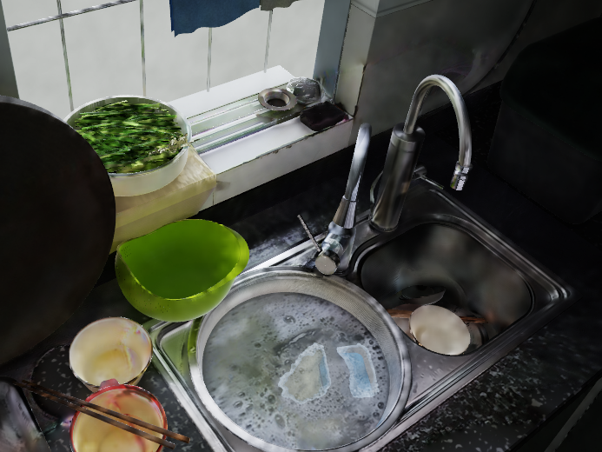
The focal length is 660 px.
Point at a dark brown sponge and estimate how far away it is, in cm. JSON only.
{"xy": [316, 121], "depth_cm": 124.5}
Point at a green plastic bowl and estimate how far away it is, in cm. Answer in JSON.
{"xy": [208, 255], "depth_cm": 115.2}
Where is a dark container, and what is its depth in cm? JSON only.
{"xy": [589, 68], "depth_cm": 118.7}
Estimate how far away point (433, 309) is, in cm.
129.7
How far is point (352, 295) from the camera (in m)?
1.149
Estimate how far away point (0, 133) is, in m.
0.845
